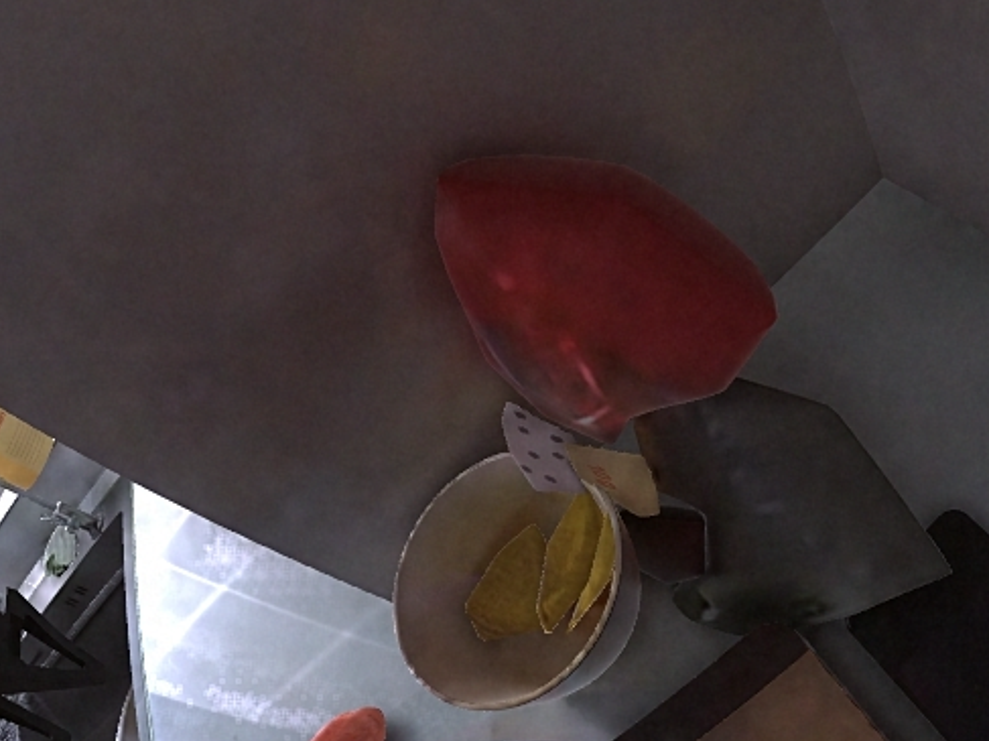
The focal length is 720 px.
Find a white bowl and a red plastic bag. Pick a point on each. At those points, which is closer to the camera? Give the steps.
White bowl: at (508, 571), depth: about 36.1 cm
Red plastic bag: at (579, 293), depth: about 23.1 cm
Depths: 23.1 < 36.1
Closer: red plastic bag
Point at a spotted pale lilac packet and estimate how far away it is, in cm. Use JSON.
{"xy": [549, 461], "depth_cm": 34.1}
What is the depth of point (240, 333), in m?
0.287
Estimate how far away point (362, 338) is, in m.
0.315
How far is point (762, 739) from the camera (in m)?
0.267
